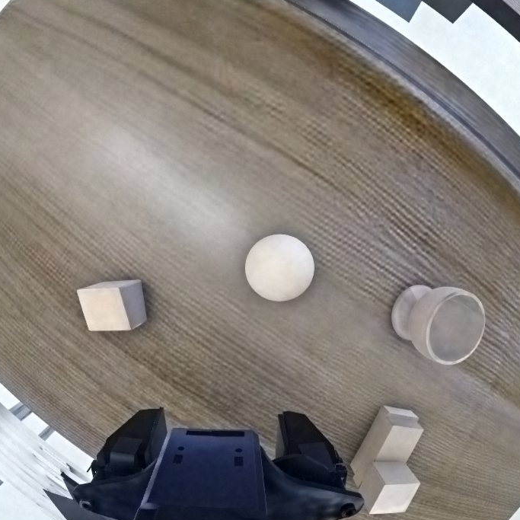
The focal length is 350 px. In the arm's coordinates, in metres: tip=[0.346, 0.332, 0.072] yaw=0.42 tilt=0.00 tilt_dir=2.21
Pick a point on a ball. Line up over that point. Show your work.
Ball: at (289, 270)
Spot straight below the gripper: (227, 373)
Offset right in the picture ≈ 0.037 m
Offset up in the picture ≈ 0.078 m
Picture right, in the arm's axes = (cos(yaw), sin(yaw)) = (cos(0.42), sin(0.42)) = (0.913, 0.408)
Picture up, in the arm's axes = (-sin(yaw), cos(yaw)) = (-0.408, 0.913)
Move = offset right × picture right + offset up × picture up = 0.037 × (0.913, 0.408) + 0.078 × (-0.408, 0.913) = (0.002, 0.086) m
Goal = tip + move = (0.346, 0.332) + (0.002, 0.086) = (0.348, 0.418) m
Length of the move = √(0.002² + 0.086²) = 0.086 m
Lined up already (within 0.02 m)? 0.086 ≥ 0.02, so no
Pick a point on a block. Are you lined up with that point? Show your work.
Block: at (390, 482)
Spot straight below the gripper: (227, 373)
Offset right in the picture ≈ 0.109 m
Offset up in the picture ≈ -0.070 m
Picture right, in the arm's axes = (cos(yaw), sin(yaw)) = (cos(0.42), sin(0.42)) = (0.913, 0.408)
Picture up, in the arm's axes = (-sin(yaw), cos(yaw)) = (-0.408, 0.913)
Move = offset right × picture right + offset up × picture up = 0.109 × (0.913, 0.408) + (-0.070) × (-0.408, 0.913) = (0.128, -0.019) m
Goal = tip + move = (0.346, 0.332) + (0.128, -0.019) = (0.474, 0.313) m
Length of the move = √(0.128² + (-0.019)²) = 0.129 m
Lined up (within 0.02 m)? 0.129 ≥ 0.02, so no
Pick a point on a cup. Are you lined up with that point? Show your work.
Cup: at (455, 336)
Spot straight below the gripper: (227, 373)
Offset right in the picture ≈ 0.155 m
Offset up in the picture ≈ 0.027 m
Picture right, in the arm's axes = (cos(yaw), sin(yaw)) = (cos(0.42), sin(0.42)) = (0.913, 0.408)
Picture up, in the arm's axes = (-sin(yaw), cos(yaw)) = (-0.408, 0.913)
Move = offset right × picture right + offset up × picture up = 0.155 × (0.913, 0.408) + 0.027 × (-0.408, 0.913) = (0.130, 0.088) m
Goal = tip + move = (0.346, 0.332) + (0.130, 0.088) = (0.476, 0.420) m
Length of the move = √(0.130² + 0.088²) = 0.157 m
Lined up (within 0.02 m)? 0.157 ≥ 0.02, so no
